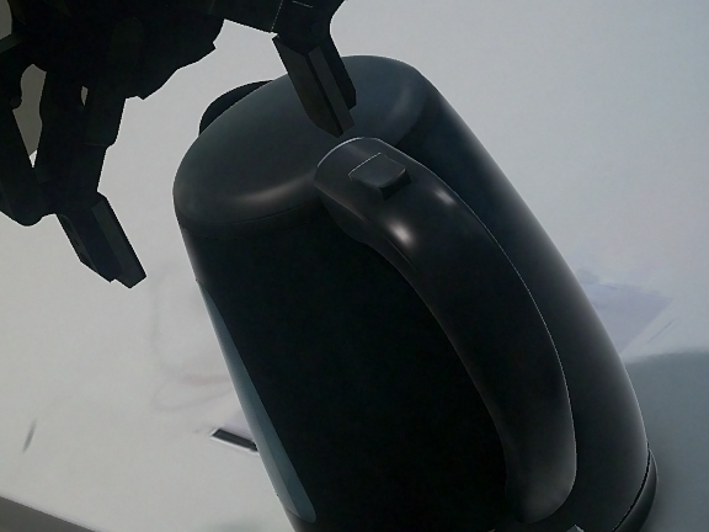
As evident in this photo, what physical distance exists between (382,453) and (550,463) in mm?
74

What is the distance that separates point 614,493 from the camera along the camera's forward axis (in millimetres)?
1415

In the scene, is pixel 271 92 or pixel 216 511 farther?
pixel 216 511

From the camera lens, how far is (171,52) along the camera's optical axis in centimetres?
113.6

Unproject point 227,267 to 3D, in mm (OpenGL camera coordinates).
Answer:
(-51, -1, -1366)

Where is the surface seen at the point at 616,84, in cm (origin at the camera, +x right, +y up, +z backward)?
(13.5, 9.3, -175.5)

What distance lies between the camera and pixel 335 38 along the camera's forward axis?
1.920 metres

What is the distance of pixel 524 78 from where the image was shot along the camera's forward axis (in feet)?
5.897

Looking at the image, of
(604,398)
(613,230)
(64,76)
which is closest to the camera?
(64,76)

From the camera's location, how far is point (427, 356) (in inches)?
53.41

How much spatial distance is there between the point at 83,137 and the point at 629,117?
2.108 feet

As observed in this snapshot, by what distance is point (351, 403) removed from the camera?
1364 millimetres

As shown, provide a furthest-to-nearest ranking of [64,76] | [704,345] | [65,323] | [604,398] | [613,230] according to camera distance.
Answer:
[65,323] > [613,230] > [704,345] > [604,398] > [64,76]

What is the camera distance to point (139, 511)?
160.4cm

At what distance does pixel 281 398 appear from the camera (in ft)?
4.529

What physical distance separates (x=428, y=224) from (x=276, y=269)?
0.086 metres

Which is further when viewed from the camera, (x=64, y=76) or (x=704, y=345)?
(x=704, y=345)

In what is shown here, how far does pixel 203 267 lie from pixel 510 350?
0.496 feet

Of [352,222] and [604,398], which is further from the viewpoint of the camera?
[604,398]

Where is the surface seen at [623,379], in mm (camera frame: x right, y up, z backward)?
(113, -48, -1433)

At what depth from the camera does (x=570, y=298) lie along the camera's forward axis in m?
1.404

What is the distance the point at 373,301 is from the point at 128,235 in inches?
19.54

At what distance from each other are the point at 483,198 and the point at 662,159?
0.321 metres
